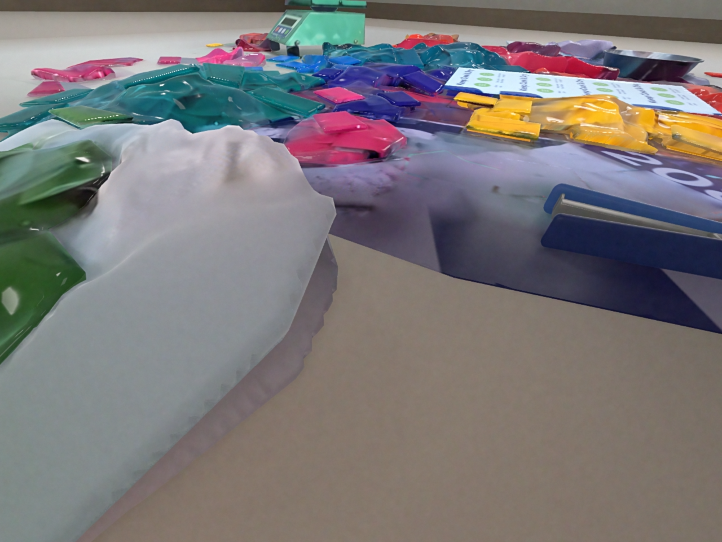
dist the blue stapler at (588,220) to the yellow packet at (491,123)?
[a] 0.088 metres [b] 0.184 metres [c] 0.042 metres [d] 0.385 metres
[b]
Would you say the yellow packet at (491,123) or the blue stapler at (588,220) is farther from the camera?
[a] the yellow packet [b] the blue stapler
[a]
What's the as-the-crow-flies distance from the spot at (177,249) to the spot at (470,63)?
[a] 0.890 metres [b] 0.566 metres
[b]
Is the spot at (501,178) at less than 0.5 metres from the camera?
[a] No [b] Yes
[b]
Distance from the spot at (305,112) to the spot at (176,215)?
[a] 0.453 metres [b] 0.221 metres
[b]
How far does the spot at (177,249) lie from the point of view of this shot?
[a] 0.142 metres [b] 0.089 metres
[b]
If you measured straight from the spot at (312,204) to the spot at (357,58) with a ruler, what would you get?
[a] 1.941 metres [b] 1.007 metres [c] 0.523 metres [d] 3.740 metres
[c]
Figure out whether the spot at (470,63) or the spot at (305,112) is nearer the camera.
[a] the spot at (305,112) [b] the spot at (470,63)
[a]
